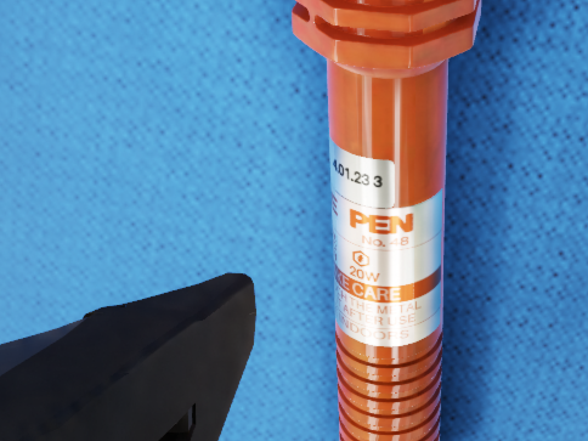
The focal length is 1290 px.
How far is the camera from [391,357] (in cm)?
19.9

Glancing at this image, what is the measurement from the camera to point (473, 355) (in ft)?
0.722

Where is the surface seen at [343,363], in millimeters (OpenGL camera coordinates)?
(8, -23, -206)

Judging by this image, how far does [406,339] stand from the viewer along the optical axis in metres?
0.197

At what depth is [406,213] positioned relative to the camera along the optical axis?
0.184 meters

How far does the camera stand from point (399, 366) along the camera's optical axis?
0.200m

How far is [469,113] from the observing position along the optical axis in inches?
7.71

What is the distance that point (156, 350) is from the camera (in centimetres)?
13.3

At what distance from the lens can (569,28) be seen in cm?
18.6

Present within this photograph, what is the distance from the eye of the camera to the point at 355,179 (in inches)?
7.17
